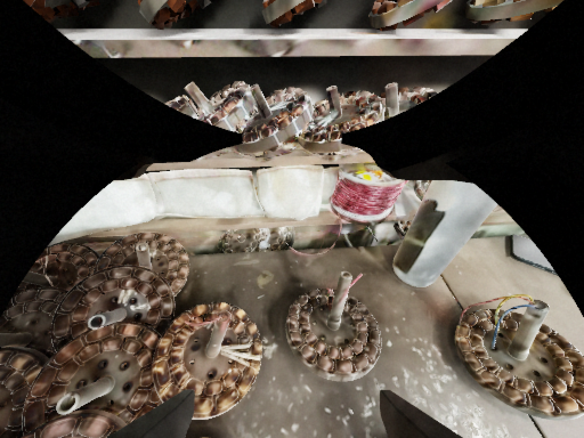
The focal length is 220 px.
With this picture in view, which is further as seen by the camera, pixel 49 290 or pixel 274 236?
pixel 274 236

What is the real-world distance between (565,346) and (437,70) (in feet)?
1.44

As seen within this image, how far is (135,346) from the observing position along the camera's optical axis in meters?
0.29

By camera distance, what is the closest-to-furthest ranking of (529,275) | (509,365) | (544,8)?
(544,8) → (509,365) → (529,275)

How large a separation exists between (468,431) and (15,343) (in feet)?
1.94

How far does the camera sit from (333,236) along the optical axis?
674 mm

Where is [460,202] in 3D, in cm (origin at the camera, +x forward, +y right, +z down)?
(27.1, 20.6, -2.0)

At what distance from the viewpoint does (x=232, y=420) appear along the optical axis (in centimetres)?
28.1

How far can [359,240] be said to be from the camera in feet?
2.28

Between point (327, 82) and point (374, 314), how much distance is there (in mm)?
401

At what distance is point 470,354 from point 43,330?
0.60 metres

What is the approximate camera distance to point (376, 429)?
275mm

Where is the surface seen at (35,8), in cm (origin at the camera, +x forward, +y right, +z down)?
(22.2, -25.7, -21.1)

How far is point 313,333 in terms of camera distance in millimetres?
305

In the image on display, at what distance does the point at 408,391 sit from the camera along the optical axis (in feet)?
0.99

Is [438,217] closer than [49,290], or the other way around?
[438,217]

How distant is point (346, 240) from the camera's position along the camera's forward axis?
2.264ft
